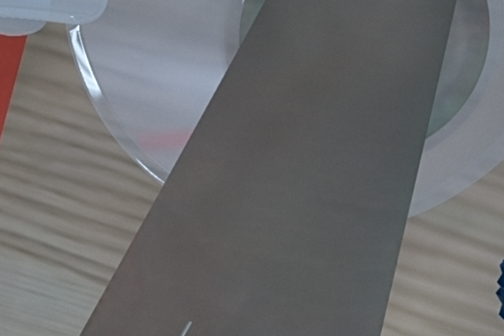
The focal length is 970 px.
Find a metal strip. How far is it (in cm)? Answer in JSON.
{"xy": [314, 227], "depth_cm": 16.1}
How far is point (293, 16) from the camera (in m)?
0.22
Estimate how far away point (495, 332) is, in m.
0.25
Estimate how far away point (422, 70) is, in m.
0.20
